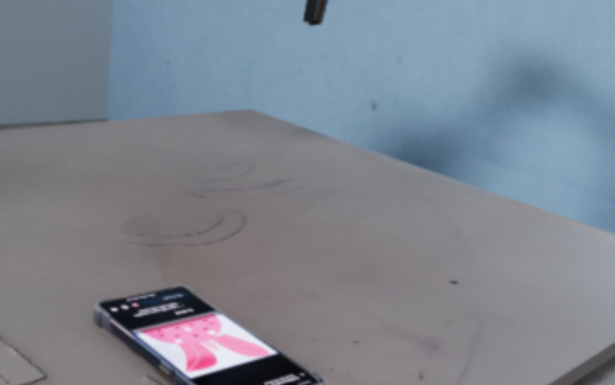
Question: Depth estimate for the surface at (19, 352), please. Answer in a sentence.
Answer: The depth is 567mm.

Question: How far is the surface at (450, 211) from where the picture was taken? Tell me briefly.
Answer: Roughly 993mm from the viewpoint.

Question: Depth estimate for the surface at (308, 293), please. Answer in a sentence.
Answer: The camera is 719mm from the surface at (308, 293).

Question: which of the surface at (373, 231) and the surface at (174, 136) does the camera see from farther away
Answer in a sentence.
Answer: I think the surface at (174, 136).

Question: The surface at (607, 312) is further than the surface at (166, 365) by how much? Tell me briefly.
Answer: 217mm farther.

Question: Now find how far the surface at (308, 293) is from the surface at (174, 136). Tell me briefly.
Answer: Roughly 488mm.

